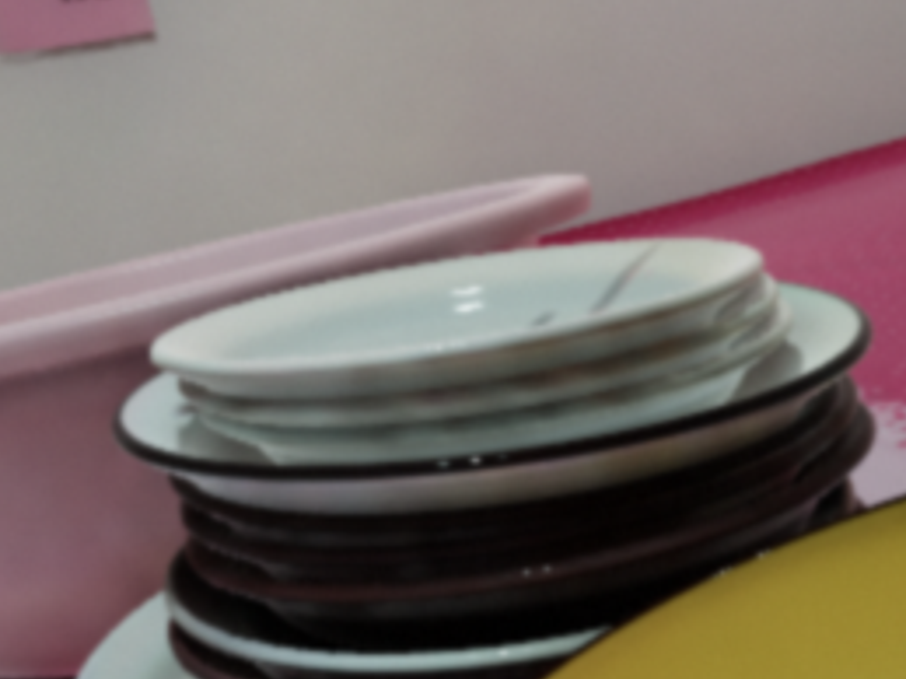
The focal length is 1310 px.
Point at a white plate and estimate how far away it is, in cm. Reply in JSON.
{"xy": [459, 323], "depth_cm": 34.7}
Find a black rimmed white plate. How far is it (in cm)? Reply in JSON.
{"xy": [841, 327], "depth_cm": 29.1}
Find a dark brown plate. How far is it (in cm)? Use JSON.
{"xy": [379, 530], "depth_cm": 23.9}
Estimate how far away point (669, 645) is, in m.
0.210
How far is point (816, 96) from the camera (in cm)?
129.0
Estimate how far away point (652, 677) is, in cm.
20.8
